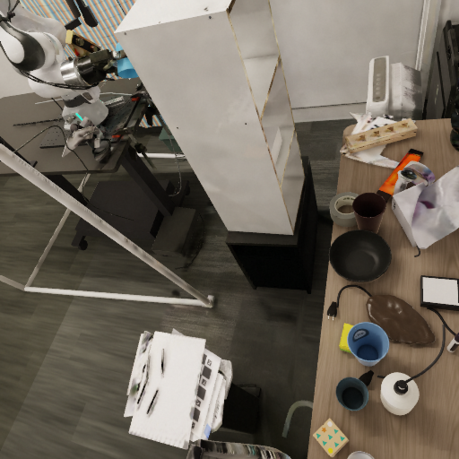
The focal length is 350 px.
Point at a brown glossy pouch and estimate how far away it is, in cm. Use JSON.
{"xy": [396, 310], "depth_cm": 94.7}
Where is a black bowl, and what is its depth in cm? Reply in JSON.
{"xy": [371, 255], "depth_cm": 106.7}
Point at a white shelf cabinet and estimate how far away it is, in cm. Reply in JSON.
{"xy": [221, 96], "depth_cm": 93.2}
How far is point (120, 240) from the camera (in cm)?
121.8
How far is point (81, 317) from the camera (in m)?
2.18
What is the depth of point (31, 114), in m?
1.87
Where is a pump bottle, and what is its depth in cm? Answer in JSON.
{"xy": [393, 393], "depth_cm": 75.4}
